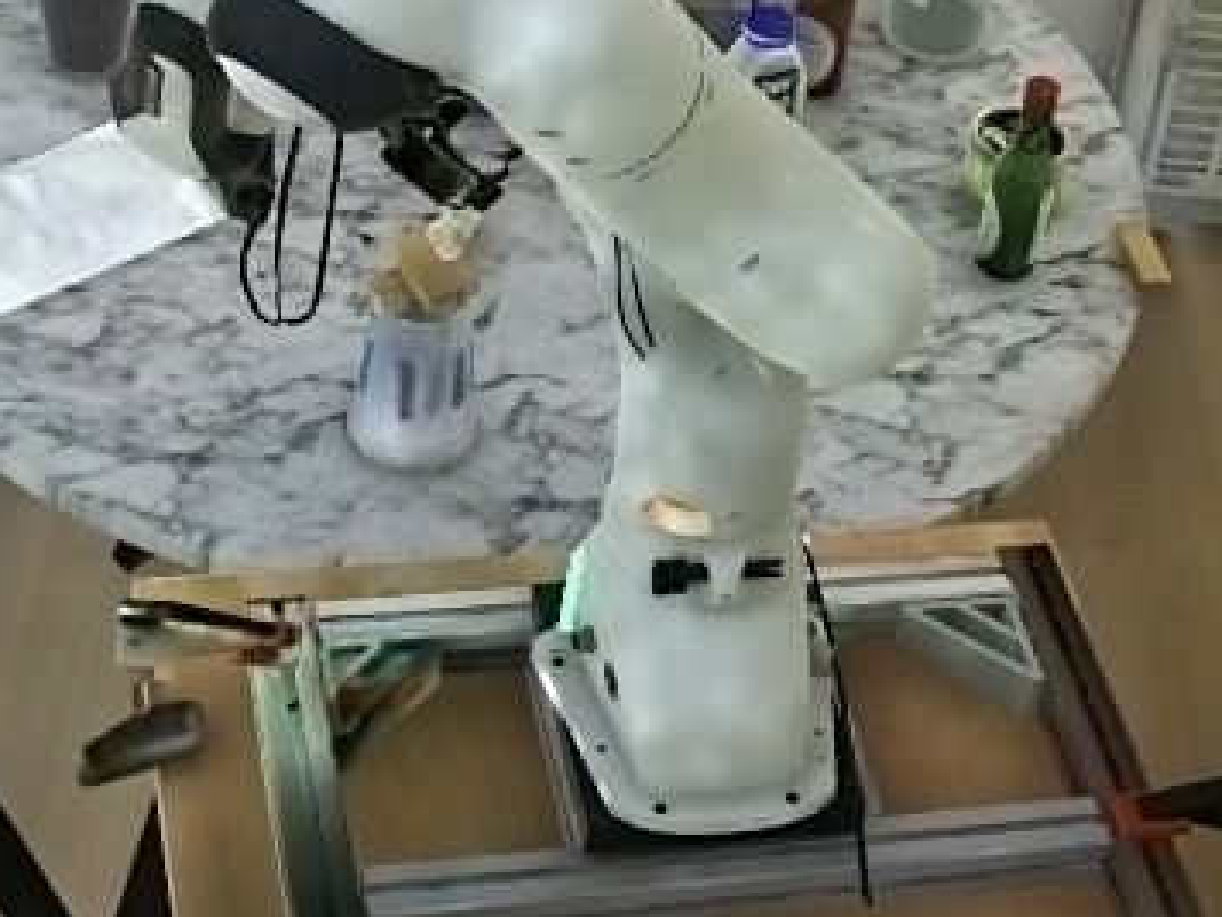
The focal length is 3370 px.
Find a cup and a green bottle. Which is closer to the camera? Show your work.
Cup: pixel (427, 427), depth ≈ 234.5 cm
Green bottle: pixel (997, 255), depth ≈ 260.8 cm
Depths: 234.5 < 260.8
Closer to the camera: cup
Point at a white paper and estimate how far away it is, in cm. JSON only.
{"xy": [80, 200], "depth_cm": 254.1}
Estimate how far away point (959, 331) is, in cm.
256.8
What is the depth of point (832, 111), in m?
2.78
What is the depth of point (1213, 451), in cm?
364.6
